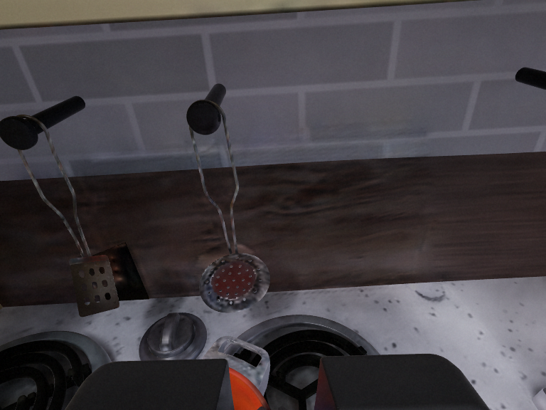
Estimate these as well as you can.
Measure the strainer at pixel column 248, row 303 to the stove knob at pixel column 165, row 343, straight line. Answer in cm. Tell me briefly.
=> Estimated: 8.0cm.
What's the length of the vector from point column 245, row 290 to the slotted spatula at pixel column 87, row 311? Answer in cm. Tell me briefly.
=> Somewhere around 11.0cm.
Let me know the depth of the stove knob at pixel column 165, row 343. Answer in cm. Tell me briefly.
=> I'd say 24.5cm.
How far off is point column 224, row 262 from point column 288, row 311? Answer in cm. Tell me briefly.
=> I'd say 10.4cm.
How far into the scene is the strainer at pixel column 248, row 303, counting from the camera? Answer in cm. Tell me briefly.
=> 22.1cm from the camera.
